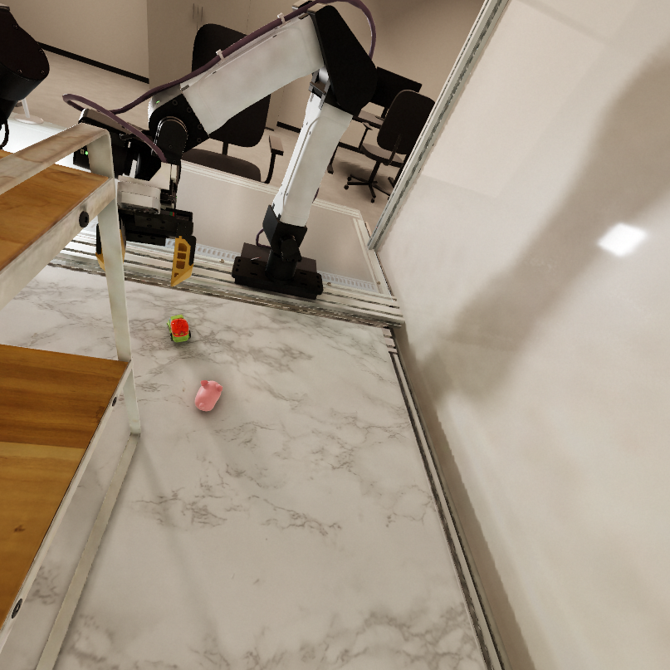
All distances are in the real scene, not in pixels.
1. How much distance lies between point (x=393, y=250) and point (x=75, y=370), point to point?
0.771 m
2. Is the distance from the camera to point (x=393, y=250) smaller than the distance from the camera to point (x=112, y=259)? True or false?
false
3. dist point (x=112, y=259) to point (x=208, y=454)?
0.289 m
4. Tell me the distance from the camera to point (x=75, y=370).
0.245 m
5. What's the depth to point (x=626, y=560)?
0.343 m
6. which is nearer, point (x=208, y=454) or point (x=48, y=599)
point (x=48, y=599)
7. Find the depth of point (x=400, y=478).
0.482 m
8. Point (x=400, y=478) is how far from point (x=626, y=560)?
0.227 m
